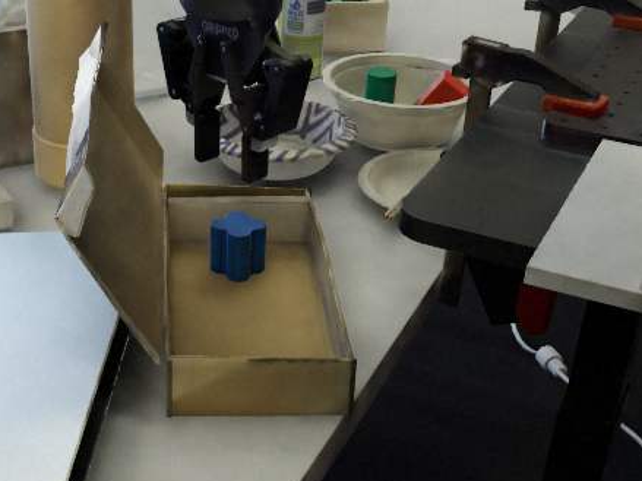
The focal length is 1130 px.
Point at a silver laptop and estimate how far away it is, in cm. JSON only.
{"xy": [2, 407], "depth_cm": 68.0}
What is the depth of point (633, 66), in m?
0.849
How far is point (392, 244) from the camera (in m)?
0.935
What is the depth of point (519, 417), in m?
1.968
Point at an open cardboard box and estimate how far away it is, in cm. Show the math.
Pixel: (227, 339)
Opposite edges: (90, 44), (303, 415)
Size in pixels = sqrt((303 - 90)**2 + (415 - 44)**2) = 428 px
Real size ~ 30.6 cm
Distance from the camera = focal length * real size / size in pixels = 1130 * 30.6 / 428 = 80.8 cm
